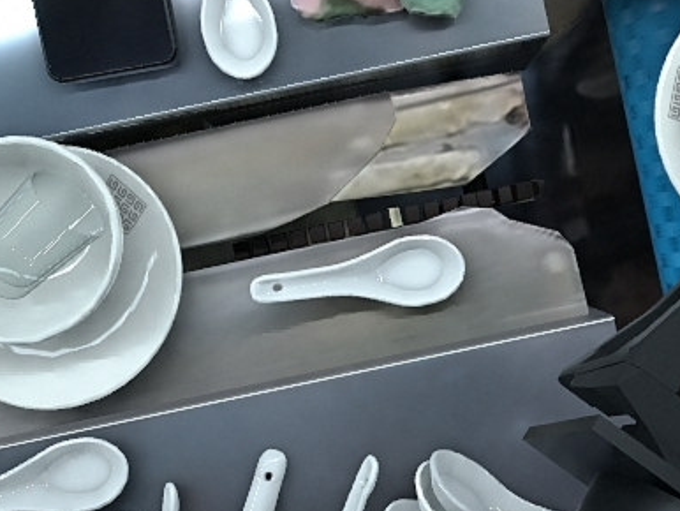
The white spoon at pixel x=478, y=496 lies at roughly 47cm from the camera.
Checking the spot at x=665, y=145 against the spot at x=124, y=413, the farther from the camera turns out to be the spot at x=124, y=413.
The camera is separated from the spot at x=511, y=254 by 49cm.
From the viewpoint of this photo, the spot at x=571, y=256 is 49cm away.
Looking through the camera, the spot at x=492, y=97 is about 50cm away.
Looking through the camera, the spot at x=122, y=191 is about 50cm away.
